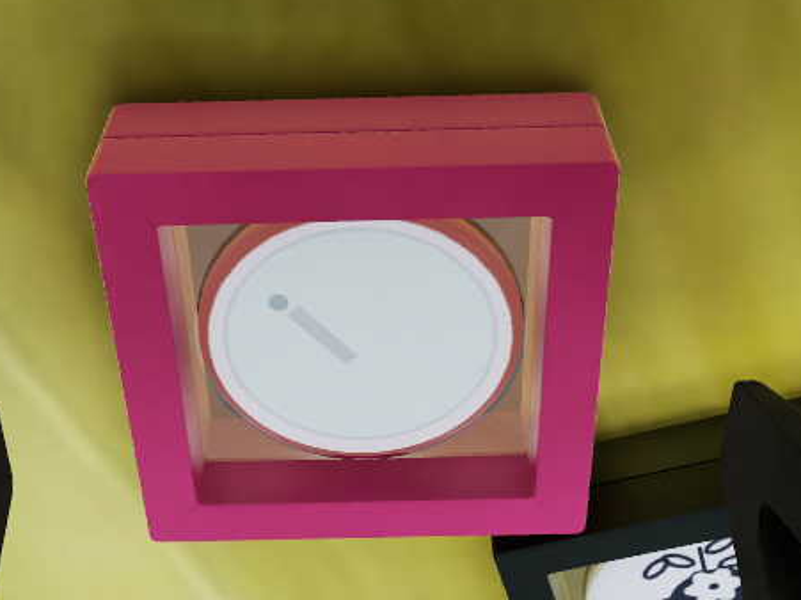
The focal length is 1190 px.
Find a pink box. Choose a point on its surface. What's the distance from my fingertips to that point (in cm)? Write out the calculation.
Where the fingertips would meet: pixel (365, 432), depth ≈ 14.6 cm
Pink box: pixel (267, 425), depth ≈ 18.1 cm
Forward = object depth − fingertip depth = 18.1 − 14.6 = 3.5 cm
Right of the fingertips ≈ -1.5 cm
Down from the fingertips ≈ 0.6 cm
Straight-line distance = √(forward² + right² + down²) = √(3.5² + (-1.5)² + 0.6²) = 3.9 cm
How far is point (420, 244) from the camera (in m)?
0.164
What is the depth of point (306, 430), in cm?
18.2
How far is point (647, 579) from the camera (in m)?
0.199
